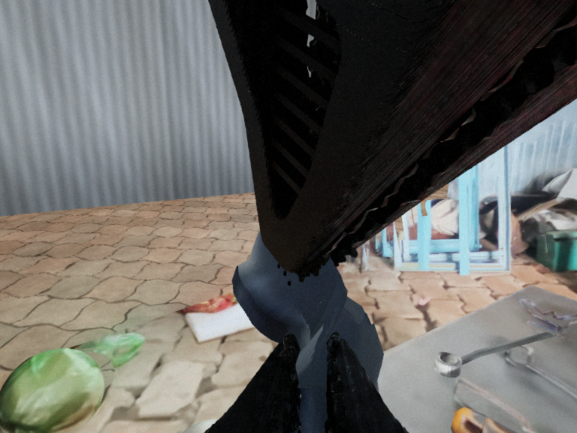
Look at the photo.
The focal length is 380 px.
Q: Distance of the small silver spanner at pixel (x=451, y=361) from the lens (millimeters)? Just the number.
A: 415
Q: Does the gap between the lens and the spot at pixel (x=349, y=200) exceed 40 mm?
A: yes
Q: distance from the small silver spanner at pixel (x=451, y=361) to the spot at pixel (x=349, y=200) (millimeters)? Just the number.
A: 430
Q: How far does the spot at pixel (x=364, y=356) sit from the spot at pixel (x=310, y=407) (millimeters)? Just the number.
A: 17
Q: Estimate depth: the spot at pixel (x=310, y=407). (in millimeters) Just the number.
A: 88
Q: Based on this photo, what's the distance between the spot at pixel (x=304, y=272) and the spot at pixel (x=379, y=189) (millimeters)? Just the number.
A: 35
